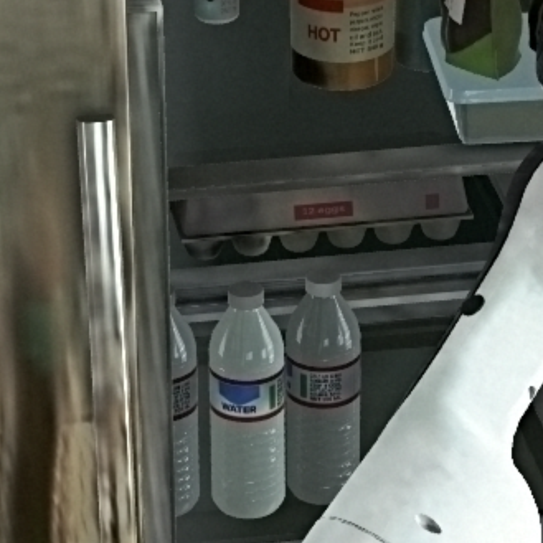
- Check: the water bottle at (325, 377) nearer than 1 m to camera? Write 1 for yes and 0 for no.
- 0
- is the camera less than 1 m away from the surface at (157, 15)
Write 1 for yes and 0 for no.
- 0
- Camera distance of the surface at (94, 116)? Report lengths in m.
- 1.98 m
